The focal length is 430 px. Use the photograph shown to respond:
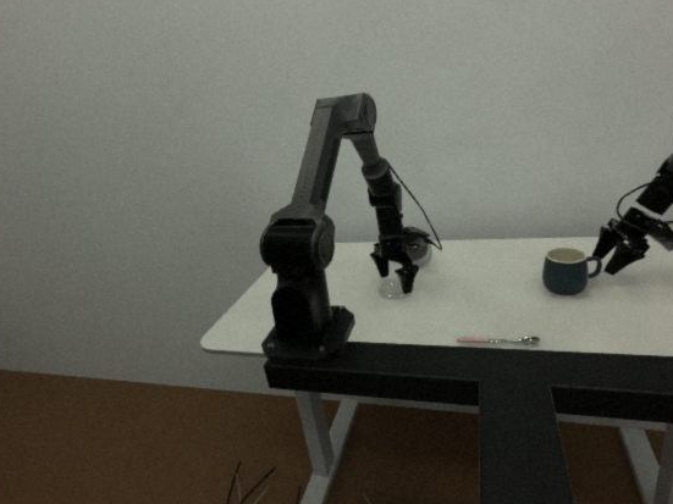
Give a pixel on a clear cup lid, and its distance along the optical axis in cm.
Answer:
[393, 284], 113.2 cm

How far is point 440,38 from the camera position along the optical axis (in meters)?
1.164

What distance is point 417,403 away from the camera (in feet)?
5.675

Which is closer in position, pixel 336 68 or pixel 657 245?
pixel 657 245

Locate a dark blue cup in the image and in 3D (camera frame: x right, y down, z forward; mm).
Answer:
[567,281], at (501, 63, 939)

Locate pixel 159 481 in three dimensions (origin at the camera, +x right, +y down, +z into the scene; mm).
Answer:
(-652, 845, 1610)

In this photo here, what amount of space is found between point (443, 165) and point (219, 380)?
1.405 meters

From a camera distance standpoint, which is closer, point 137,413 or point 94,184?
point 94,184

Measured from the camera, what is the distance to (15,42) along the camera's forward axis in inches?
61.08

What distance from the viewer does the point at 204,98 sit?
1.435 m

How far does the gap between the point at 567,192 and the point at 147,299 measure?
1693 millimetres

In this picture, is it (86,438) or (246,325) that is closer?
(246,325)

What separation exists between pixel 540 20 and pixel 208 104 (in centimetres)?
101.8

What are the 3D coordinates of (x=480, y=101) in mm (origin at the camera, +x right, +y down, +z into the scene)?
(404, -422, 1203)

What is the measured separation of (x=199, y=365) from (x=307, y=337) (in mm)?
1561

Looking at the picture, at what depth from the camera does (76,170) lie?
1723 millimetres

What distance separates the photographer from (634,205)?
120.5 centimetres

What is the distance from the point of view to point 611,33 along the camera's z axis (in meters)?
1.055

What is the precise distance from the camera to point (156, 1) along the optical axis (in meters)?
1.342
